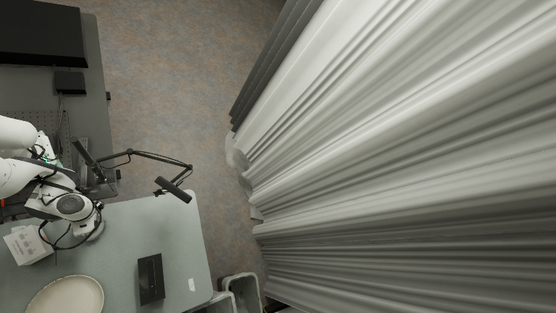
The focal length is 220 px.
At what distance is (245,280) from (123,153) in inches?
51.47

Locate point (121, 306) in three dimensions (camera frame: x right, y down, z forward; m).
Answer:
(-0.718, 0.685, 1.028)

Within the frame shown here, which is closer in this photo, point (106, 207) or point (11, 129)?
point (11, 129)

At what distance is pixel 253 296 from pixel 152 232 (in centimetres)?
91.2

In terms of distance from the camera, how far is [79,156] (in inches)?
44.47

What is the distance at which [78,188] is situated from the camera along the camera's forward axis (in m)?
1.091

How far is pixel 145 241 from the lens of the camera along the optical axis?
1.152 m

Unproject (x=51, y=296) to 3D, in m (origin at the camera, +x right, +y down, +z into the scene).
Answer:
(-0.946, 0.586, 0.939)

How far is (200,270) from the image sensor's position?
1.217 m

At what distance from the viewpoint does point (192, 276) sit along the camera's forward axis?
1192mm

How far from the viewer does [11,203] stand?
0.971 meters

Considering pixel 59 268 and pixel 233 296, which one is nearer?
pixel 59 268

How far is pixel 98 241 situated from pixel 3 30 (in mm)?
1146

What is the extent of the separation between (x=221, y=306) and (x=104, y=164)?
1.089 meters

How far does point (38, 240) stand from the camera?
0.920 metres

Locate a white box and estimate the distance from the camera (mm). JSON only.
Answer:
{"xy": [27, 250], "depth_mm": 897}

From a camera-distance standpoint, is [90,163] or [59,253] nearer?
[90,163]

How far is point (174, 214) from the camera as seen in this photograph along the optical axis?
1255 mm
